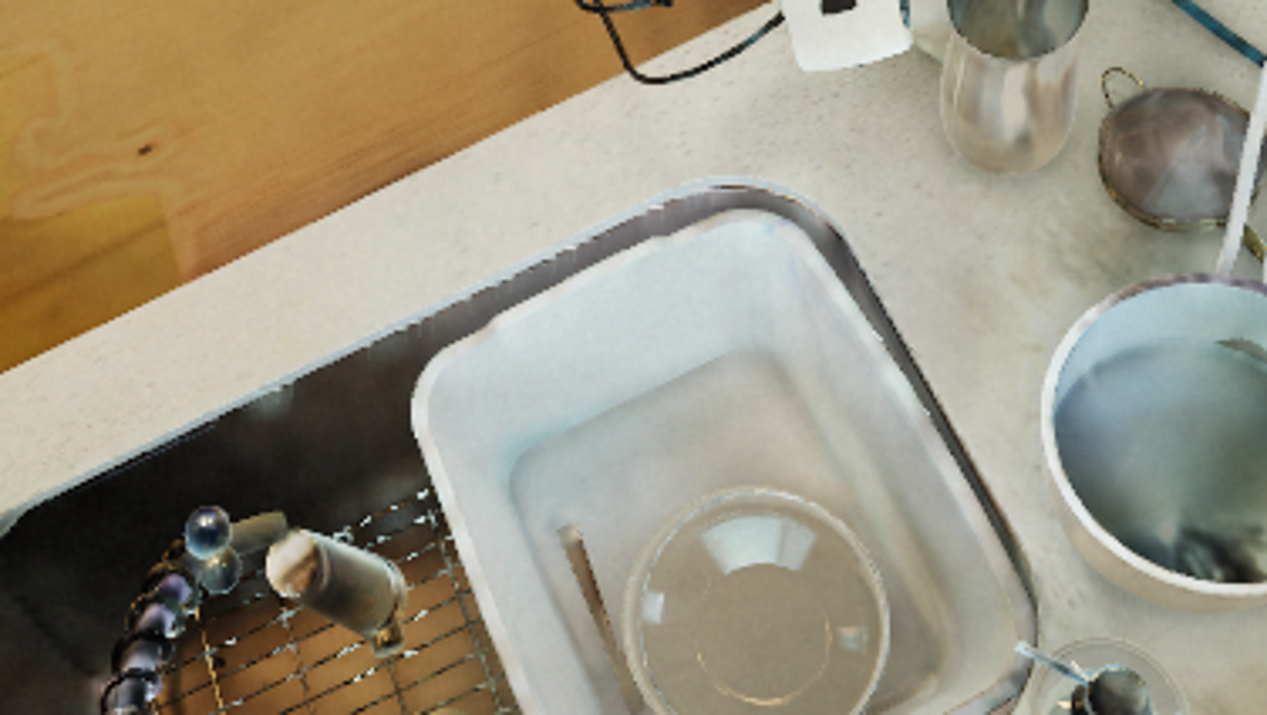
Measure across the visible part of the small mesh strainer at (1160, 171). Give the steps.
Actual size ≈ 8.8 cm
Edges: (1150, 225), (1178, 88)
Size in the image = √((1178 − 1150)² + (225 − 88)²) = 140 px
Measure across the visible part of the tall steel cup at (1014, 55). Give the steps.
Actual size ≈ 7.5 cm
Edges: (947, 51), (1077, 60)
Size in the image = √((1077 − 947)² + (60 − 51)²) = 130 px
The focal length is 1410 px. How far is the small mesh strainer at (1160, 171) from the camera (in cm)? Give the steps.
Distance = focal length × actual size ÷ size in the image = 1410 × 8.8 ÷ 140 = 88.6 cm
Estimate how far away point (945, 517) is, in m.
0.913
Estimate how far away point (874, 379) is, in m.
0.952
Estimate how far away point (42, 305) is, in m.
2.146
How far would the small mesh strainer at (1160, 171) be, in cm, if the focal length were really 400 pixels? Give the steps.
Distance = focal length × actual size ÷ size in the image = 400 × 8.8 ÷ 140 = 25.1 cm
